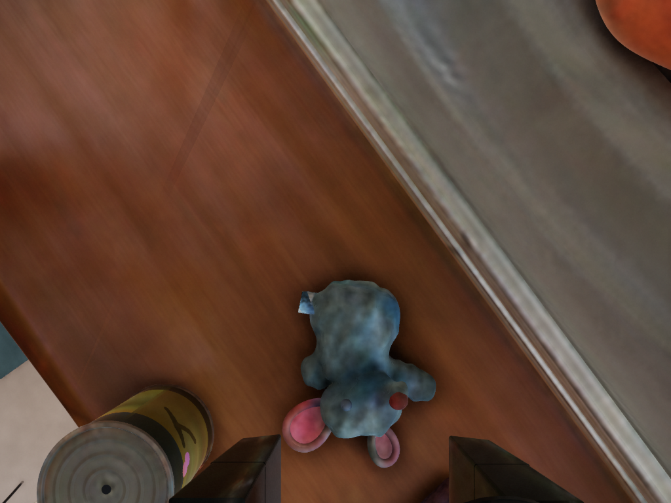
Input: What's the forward offset of the blue stuffed toy near (371, 390) from the fingertips along the tool axis (mm)?
Output: 44 mm forward.
Input: what correction lines the end effector up with the blue stuffed toy near (371, 390)? horizontal and vertical
Measure in mm.
Output: Move 5 mm to the right and 14 mm up.
Input: how much do we translate the arm in the plane at right angles to the fingers to target the point at (155, 71)
Measure in mm.
Output: 88 mm to the left and 148 mm up to line up with the point at (155, 71).
Input: how far from the point at (524, 252) are the gripper tips right now
Measure in mm.
Output: It measures 85 mm.
Input: I'm aiming for the point at (149, 338): left or right from here?
Output: Left, that's it.
Input: How far must you still advance to be level with the point at (155, 71) (mm)?
Output: Estimated 71 mm.
Input: Need the vertical delta between the gripper's pointing axis and the point at (149, 338) in gripper coordinates. Measure in mm.
Output: 30 mm up in the tool frame.
